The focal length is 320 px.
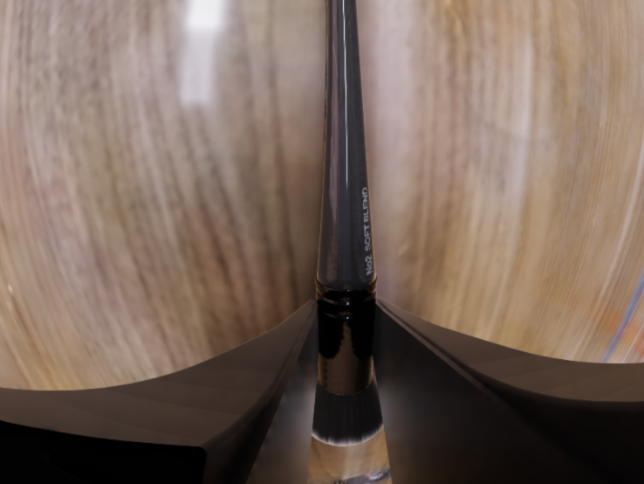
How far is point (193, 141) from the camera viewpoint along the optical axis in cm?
7.5

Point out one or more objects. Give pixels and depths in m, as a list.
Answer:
- makeup brush (352, 337): 0.085 m

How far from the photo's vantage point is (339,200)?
0.246ft

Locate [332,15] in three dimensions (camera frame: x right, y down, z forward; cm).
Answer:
(0.2, -5.3, 6.3)

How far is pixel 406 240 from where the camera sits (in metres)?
0.100

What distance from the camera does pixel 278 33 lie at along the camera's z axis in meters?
0.068

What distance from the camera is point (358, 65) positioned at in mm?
67

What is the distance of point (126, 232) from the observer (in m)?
0.080

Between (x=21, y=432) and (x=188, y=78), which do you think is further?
(x=188, y=78)

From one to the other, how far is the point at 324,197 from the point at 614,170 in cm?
15.7

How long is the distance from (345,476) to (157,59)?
221 millimetres

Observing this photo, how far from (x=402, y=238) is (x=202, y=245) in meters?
0.061

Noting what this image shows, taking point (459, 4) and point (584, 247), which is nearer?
point (459, 4)

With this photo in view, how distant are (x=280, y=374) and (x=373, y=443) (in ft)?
0.494

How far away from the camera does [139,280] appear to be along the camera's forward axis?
8.6 cm

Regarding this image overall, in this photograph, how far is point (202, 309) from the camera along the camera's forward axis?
9.5 cm

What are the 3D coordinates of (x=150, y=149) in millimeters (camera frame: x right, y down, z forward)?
(-45, -24, 73)
